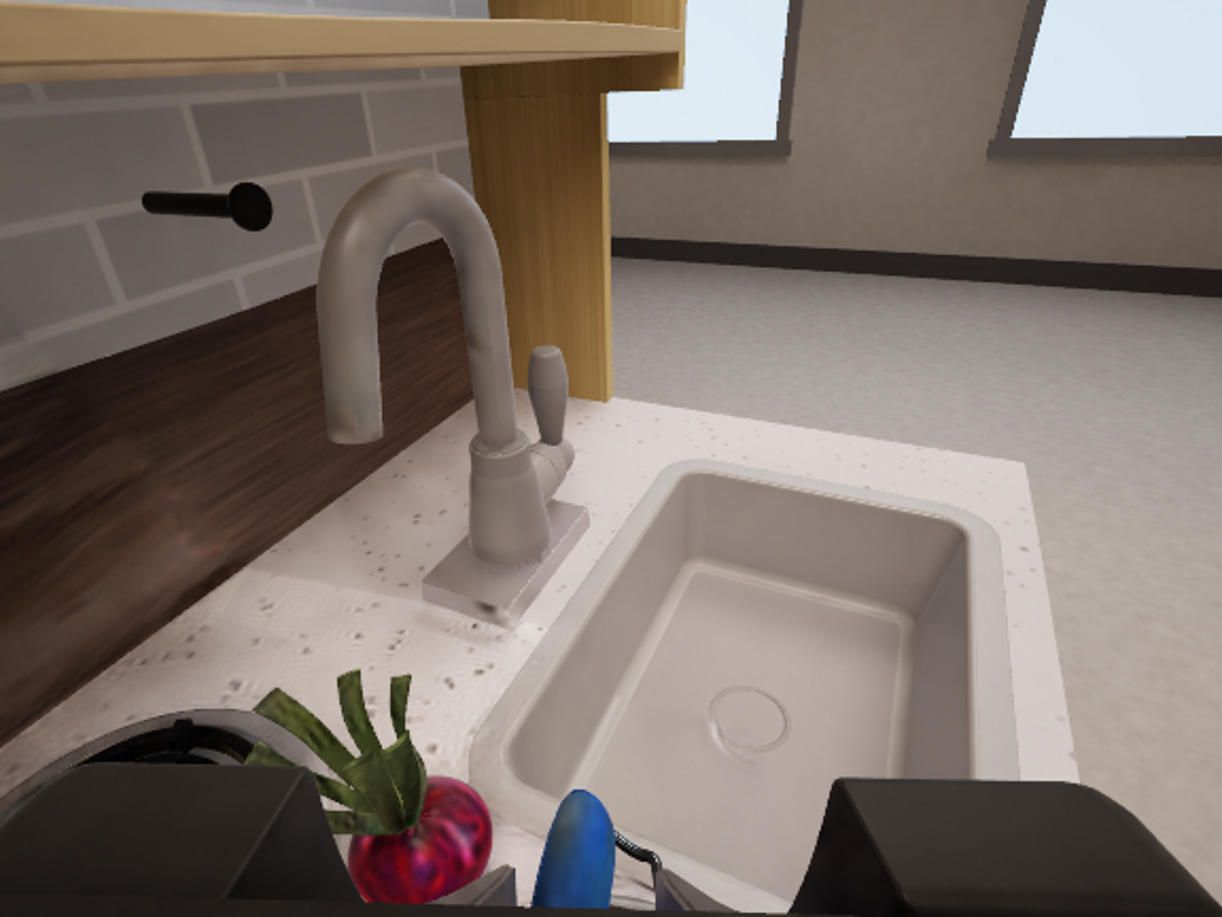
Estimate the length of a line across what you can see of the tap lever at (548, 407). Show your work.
Real size ≈ 5.6 cm
Endpoints: (548, 346), (548, 445)
Apparent size = 445 - 346 = 99 px
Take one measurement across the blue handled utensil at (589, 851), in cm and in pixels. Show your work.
Real size ≈ 1.7 cm
Endpoints: (545, 846), (614, 855)
Apparent size = √((614 - 545)² + (855 - 846)²) = 70 px
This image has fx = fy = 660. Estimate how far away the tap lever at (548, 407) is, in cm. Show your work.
Distance from the camera = focal length × real size / apparent size = 660 × 5.6 / 99 = 37.3 cm
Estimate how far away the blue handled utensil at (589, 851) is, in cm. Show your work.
Distance from the camera = focal length × real size / apparent size = 660 × 1.7 / 70 = 16.0 cm
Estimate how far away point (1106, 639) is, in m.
1.063
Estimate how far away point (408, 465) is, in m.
0.449
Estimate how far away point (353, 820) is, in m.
0.194
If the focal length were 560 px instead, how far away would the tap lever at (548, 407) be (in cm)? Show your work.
Distance from the camera = focal length × real size / apparent size = 560 × 5.6 / 99 = 31.7 cm
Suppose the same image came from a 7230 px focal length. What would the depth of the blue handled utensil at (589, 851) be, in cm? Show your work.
Distance from the camera = focal length × real size / apparent size = 7230 × 1.7 / 70 = 175.6 cm
